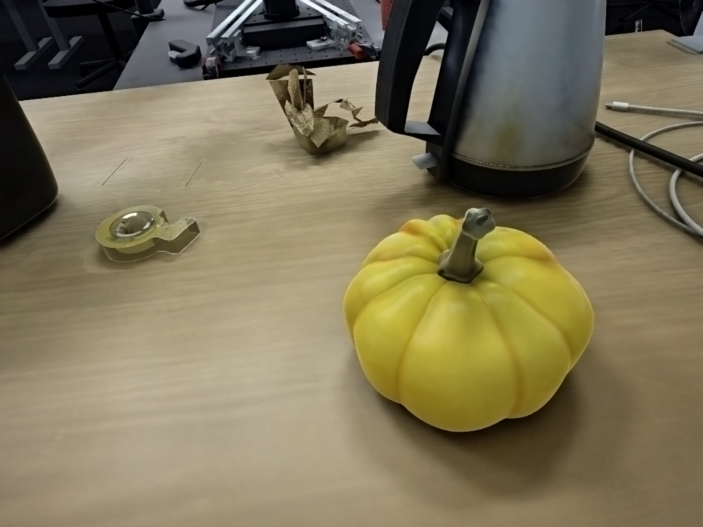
[request] How far from the crumpled brown paper at (298, 90) is the small yellow tape roll at (146, 222)? [mm]
[reply] 202 mm
[request] Which has more distance from the camera: the thin white cable at (652, 206) or the yellow pumpkin at (449, 294)?
[reply] the thin white cable
[request] Looking from the camera, how much further away is the crumpled brown paper at (298, 90) than the small yellow tape roll at (146, 222)? [mm]
[reply] 84 mm
[request] Which lies at a shorter distance from the camera: the angular c-shaped block at (185, 57) or the black power cable at (648, 148)?
[reply] the black power cable
